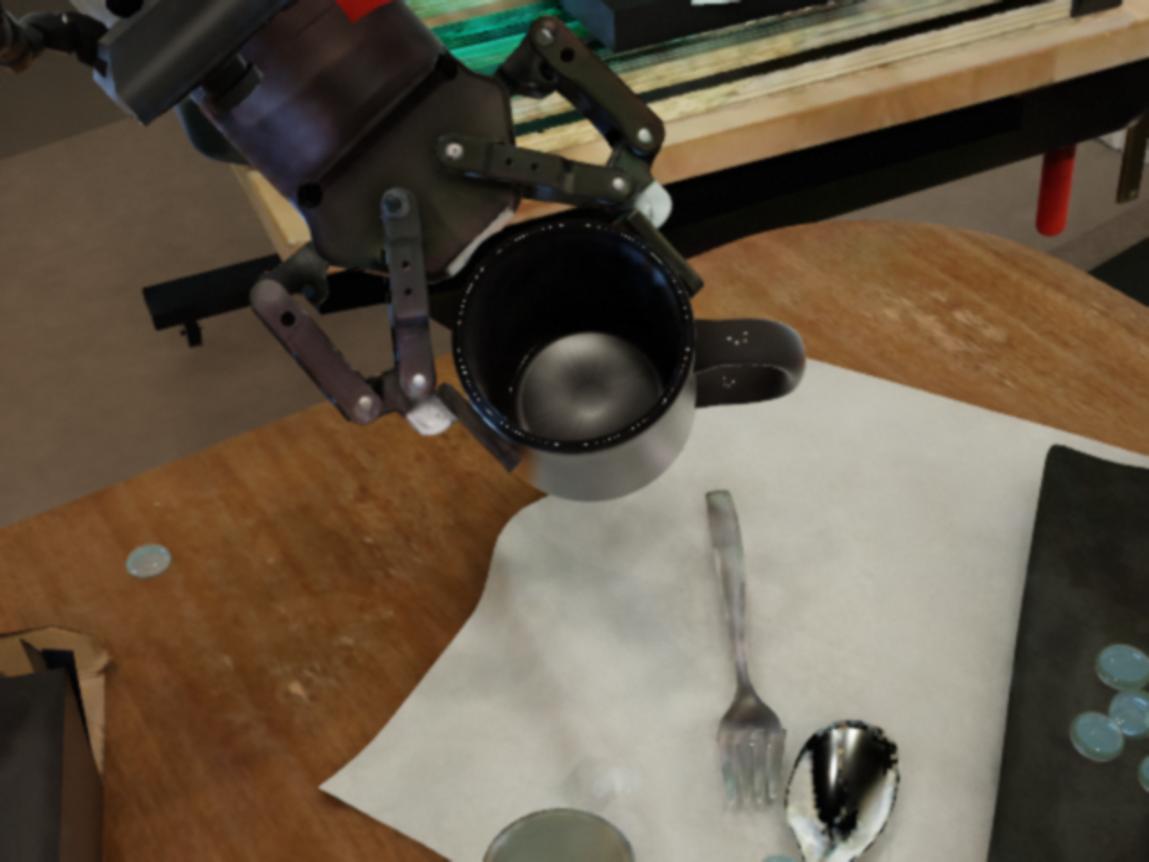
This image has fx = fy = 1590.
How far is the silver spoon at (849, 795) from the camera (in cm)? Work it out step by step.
Actual span: about 3.8 cm
Opposite edges: (789, 780), (894, 806)
Span in the image = sqrt((894 - 789)^2 + (806 - 780)^2) = 108 px
Depth = focal length * actual span / span in the image = 1590 * 3.8 / 108 = 55.9 cm
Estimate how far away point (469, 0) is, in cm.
105.6
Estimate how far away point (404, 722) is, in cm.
61.8
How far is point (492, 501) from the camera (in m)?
0.726
